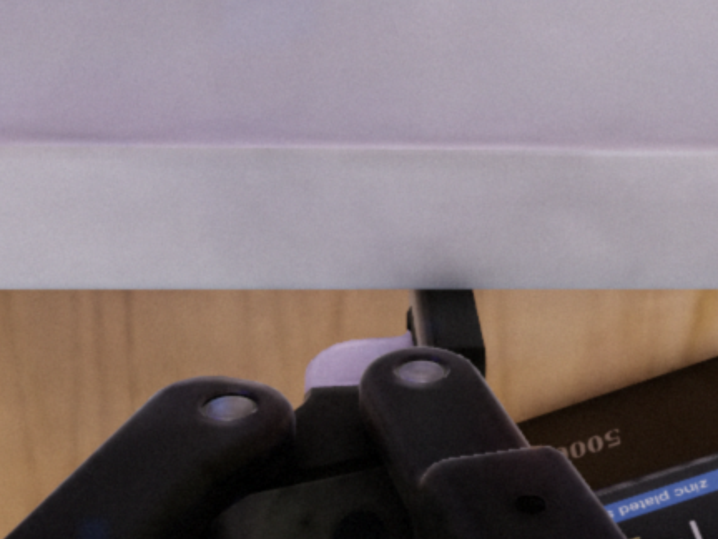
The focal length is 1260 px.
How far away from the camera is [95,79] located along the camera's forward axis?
148 mm

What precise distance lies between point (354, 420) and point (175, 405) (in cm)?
1.8

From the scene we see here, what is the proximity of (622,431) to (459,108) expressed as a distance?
0.149 metres

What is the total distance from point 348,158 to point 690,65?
0.047 m

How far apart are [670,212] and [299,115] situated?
0.140ft

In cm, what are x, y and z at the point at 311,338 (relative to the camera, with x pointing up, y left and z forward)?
(-1.5, 1.0, 27.9)

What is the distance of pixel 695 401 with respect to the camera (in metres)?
0.270

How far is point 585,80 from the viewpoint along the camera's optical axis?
0.485 ft

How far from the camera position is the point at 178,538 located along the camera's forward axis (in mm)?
103

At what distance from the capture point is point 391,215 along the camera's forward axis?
13.9cm

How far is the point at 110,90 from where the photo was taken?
0.145 m

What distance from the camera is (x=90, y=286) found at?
0.474 ft

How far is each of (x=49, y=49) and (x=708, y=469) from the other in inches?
6.51

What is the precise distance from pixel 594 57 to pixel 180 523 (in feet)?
0.267

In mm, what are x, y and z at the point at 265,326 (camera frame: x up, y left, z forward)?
(-13, 20, 277)

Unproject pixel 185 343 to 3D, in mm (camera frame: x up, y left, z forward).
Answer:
(-16, 38, 280)

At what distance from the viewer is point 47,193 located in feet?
0.452

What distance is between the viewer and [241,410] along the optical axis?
11.7 cm
